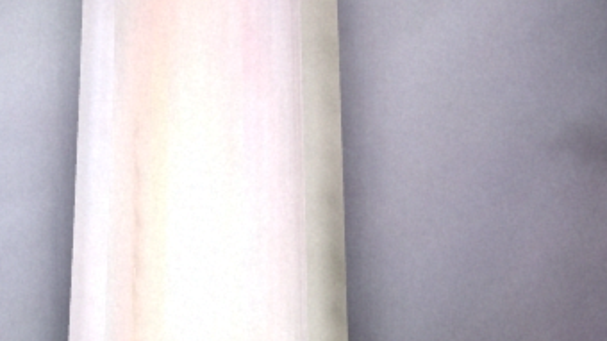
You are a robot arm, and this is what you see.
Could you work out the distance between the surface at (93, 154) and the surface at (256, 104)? Approx. 2.1 cm
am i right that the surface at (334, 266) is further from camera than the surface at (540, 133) No
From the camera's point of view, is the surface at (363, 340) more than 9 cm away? Yes
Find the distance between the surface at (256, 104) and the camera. Approx. 14.0 cm
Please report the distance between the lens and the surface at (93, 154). Approx. 13.0 cm
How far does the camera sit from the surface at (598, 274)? Approx. 14.6 cm
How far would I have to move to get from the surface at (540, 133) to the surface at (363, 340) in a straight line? Approx. 3.6 cm
